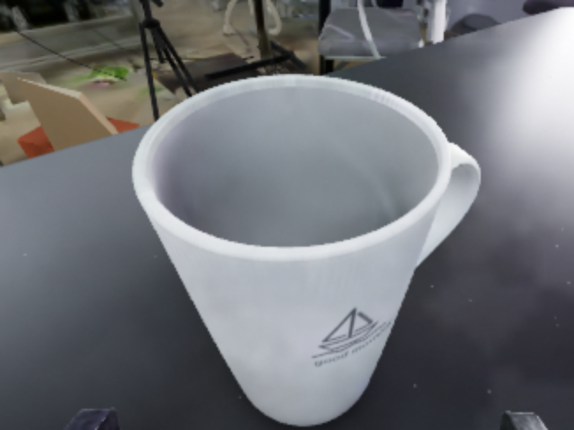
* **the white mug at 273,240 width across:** 3 inches
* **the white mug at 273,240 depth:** 7 inches
